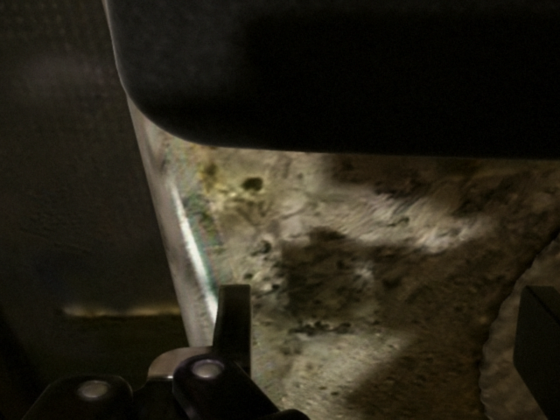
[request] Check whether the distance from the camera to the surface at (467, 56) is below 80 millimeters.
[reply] No.
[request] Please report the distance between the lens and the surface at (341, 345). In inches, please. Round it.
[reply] Maybe 13 inches.
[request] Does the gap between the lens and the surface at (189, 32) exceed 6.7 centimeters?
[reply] Yes.
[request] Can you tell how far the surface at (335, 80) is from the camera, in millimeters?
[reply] It's 153 millimeters away.
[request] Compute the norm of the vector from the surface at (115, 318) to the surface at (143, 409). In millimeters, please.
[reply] It's about 1915 millimeters.
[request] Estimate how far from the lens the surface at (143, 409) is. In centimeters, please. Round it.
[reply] Depth: 11 centimeters.
